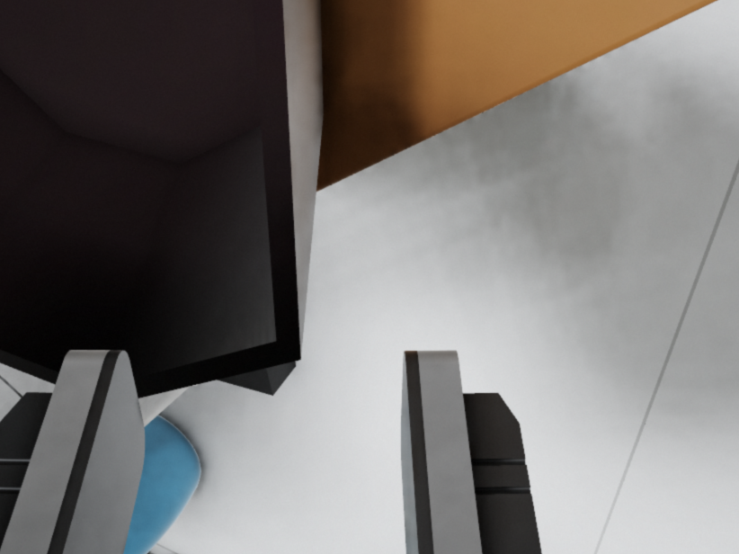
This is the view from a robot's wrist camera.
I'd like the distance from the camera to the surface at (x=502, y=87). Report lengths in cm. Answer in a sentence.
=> The distance from the camera to the surface at (x=502, y=87) is 23.9 centimetres.
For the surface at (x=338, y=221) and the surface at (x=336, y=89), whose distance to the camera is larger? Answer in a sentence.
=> Comparing the surface at (x=336, y=89) and the surface at (x=338, y=221), the more distant object is the surface at (x=338, y=221).
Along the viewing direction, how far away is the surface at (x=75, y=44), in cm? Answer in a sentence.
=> The range from the camera to the surface at (x=75, y=44) is 28.7 centimetres.
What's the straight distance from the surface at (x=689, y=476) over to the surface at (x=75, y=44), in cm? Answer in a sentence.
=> The estimated distance from the surface at (x=75, y=44) to the surface at (x=689, y=476) is 36.0 centimetres.
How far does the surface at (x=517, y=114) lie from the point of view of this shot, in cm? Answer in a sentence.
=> The photo places the surface at (x=517, y=114) at a depth of 42.1 centimetres.
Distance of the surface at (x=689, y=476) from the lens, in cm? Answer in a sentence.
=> From the lens, the surface at (x=689, y=476) is about 50.0 centimetres away.
